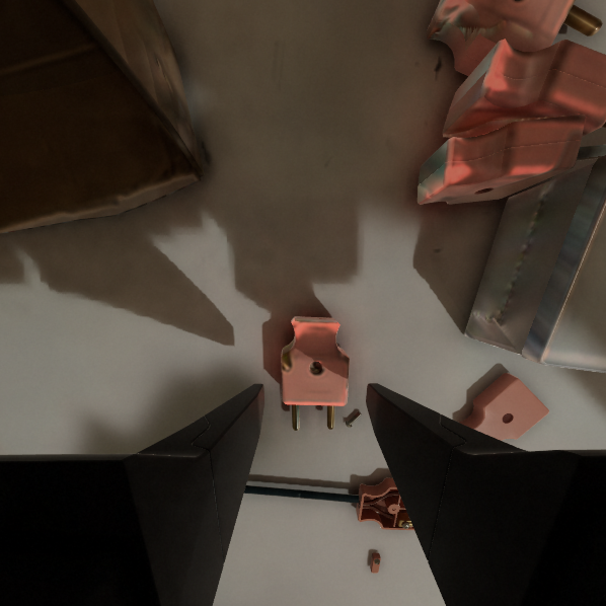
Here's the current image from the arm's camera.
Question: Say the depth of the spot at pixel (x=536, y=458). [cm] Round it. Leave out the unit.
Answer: 3

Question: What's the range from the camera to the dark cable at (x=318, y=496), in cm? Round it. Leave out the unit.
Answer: 12

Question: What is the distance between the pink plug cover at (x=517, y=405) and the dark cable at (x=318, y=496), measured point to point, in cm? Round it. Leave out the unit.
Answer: 12

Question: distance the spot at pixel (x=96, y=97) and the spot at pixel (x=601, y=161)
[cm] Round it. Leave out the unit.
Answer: 19

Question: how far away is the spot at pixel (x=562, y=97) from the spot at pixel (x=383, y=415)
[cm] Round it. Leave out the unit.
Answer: 12

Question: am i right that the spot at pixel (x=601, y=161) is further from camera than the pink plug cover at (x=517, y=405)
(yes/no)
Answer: No.

